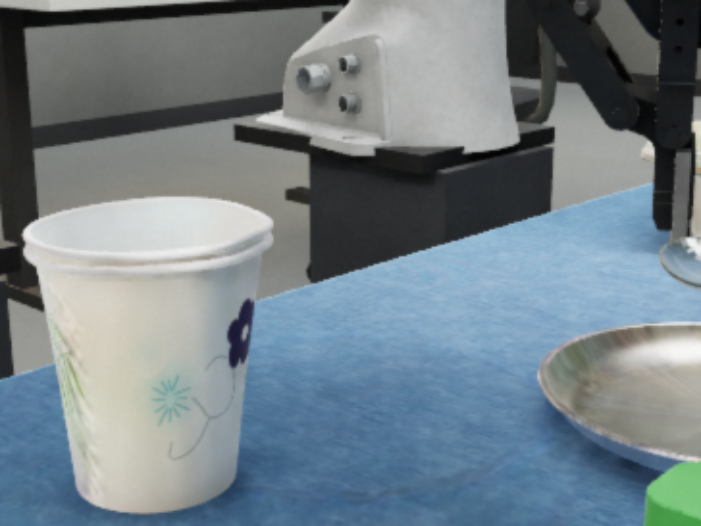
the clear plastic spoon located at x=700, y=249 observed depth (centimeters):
39.2
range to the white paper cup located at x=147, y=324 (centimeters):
34.1
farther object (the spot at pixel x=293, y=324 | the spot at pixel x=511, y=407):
spot at pixel x=293, y=324
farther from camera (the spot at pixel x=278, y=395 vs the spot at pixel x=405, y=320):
spot at pixel x=405, y=320
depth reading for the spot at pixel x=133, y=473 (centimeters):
35.9
